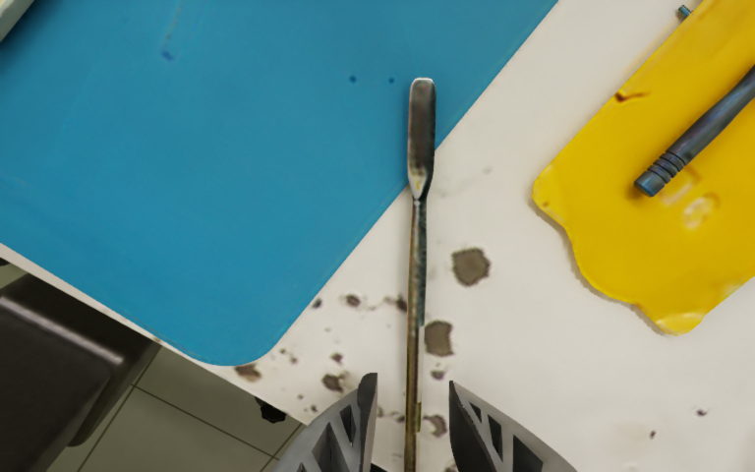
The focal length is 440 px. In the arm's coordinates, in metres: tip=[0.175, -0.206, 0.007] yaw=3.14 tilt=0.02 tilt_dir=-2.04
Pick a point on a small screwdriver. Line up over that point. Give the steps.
Small screwdriver: at (657, 180)
Where the gripper would land: (410, 394)
Offset right in the image: about 0.061 m
Offset up in the image: about 0.069 m
Image right, in the arm's axes = (cos(yaw), sin(yaw)) = (cos(3.14), sin(3.14)) = (-1.000, 0.002)
Image up, in the arm's axes = (-sin(yaw), cos(yaw)) = (-0.002, -1.000)
Move = offset right * image right + offset up * image up = 0.061 * (-1.000, 0.002) + 0.069 * (-0.002, -1.000) = (-0.061, -0.069) m
New position = tip + move = (0.175, -0.206) + (-0.061, -0.069) = (0.114, -0.275) m
Distance to move = sqrt((-0.061)^2 + (-0.069)^2) = 0.092 m
Lined up before the move (within 0.02 m)? 0.092 >= 0.02, so no
